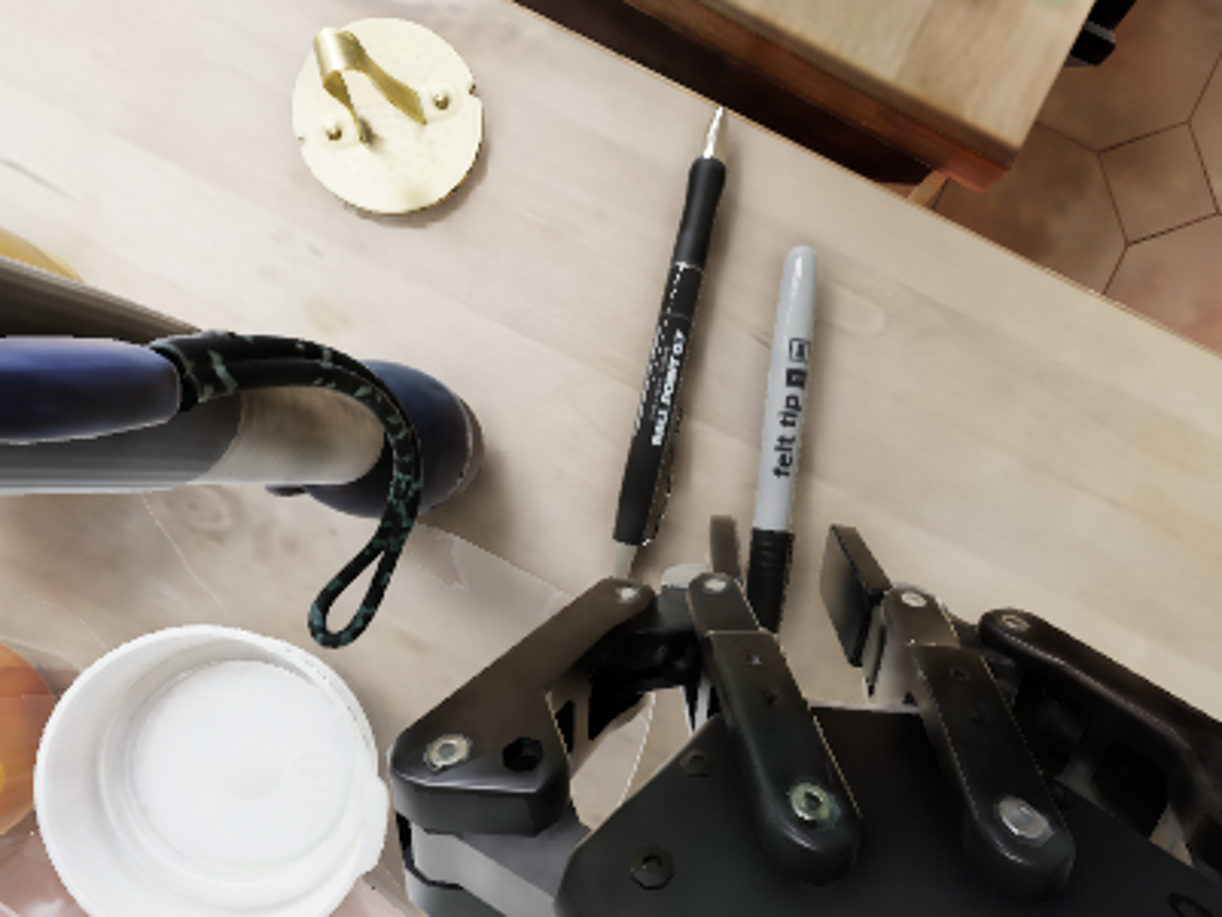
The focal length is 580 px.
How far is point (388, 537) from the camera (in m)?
0.127
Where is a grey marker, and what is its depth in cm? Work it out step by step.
Location: (799, 272)
Endpoints: (771, 529), (802, 247)
Span in pixels = sqrt((802 - 771)^2 + (529 - 247)^2) = 284 px
Real span ≈ 8.4 cm
Depth = focal length * real span / span in pixels = 580 * 8.4 / 284 = 17.2 cm
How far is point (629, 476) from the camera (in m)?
0.174
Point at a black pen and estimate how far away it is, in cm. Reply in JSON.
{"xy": [635, 510], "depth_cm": 17.3}
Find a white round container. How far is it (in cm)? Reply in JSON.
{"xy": [196, 827], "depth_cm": 18.0}
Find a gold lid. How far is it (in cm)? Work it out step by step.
Location: (367, 92)
Endpoints: (388, 19), (388, 215)
Span in pixels = 215 - 19 = 196 px
Real span ≈ 5.9 cm
Depth = focal length * real span / span in pixels = 580 * 5.9 / 196 = 17.5 cm
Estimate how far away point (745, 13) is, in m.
0.234
